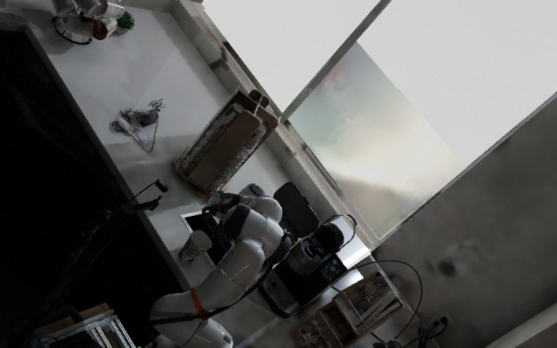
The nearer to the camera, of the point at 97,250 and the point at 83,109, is the point at 97,250.
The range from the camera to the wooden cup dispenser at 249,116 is 2.26 metres.
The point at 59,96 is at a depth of 2.47 metres.
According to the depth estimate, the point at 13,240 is 2.80 metres from the camera.
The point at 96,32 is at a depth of 2.67 metres.
